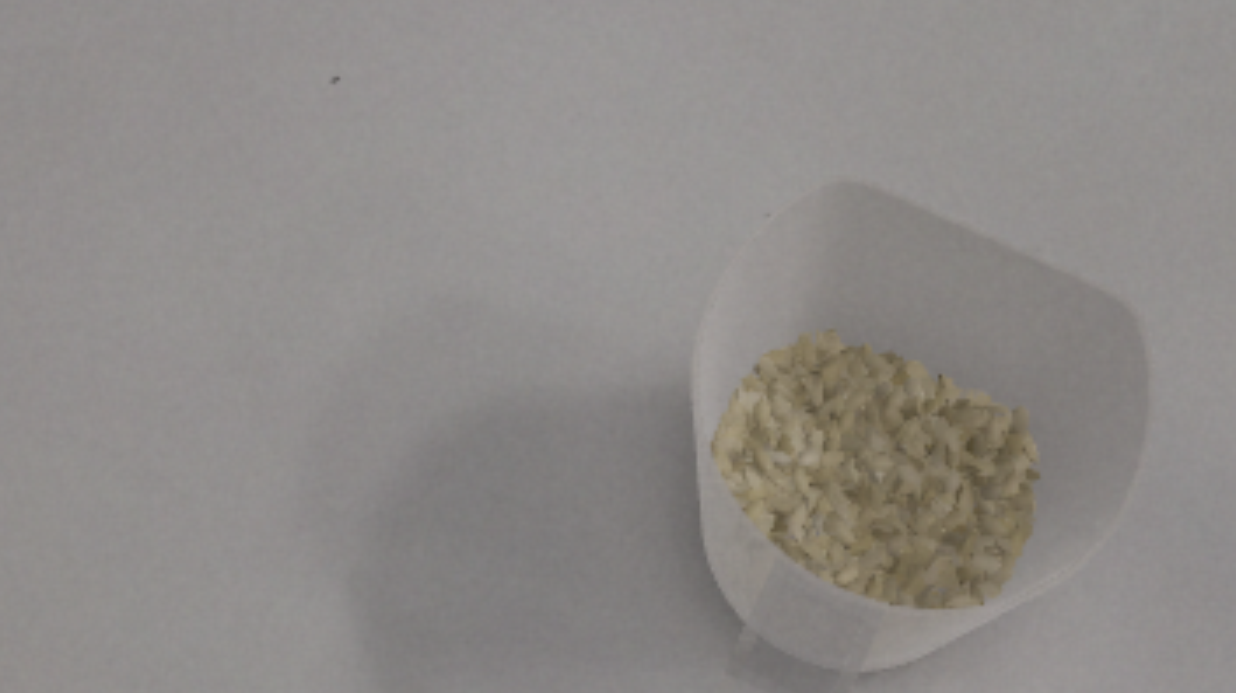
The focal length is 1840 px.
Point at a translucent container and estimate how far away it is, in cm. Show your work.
Location: (835, 477)
Edge pixels: (693, 416), (1061, 580)
Apparent size = √((1061 − 693)² + (580 − 416)²) = 403 px
Actual size ≈ 6.7 cm
Distance from the camera = focal length × actual size ÷ apparent size = 1840 × 6.7 ÷ 403 = 30.6 cm
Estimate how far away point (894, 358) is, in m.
0.330
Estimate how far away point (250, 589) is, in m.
0.339
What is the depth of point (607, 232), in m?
0.371
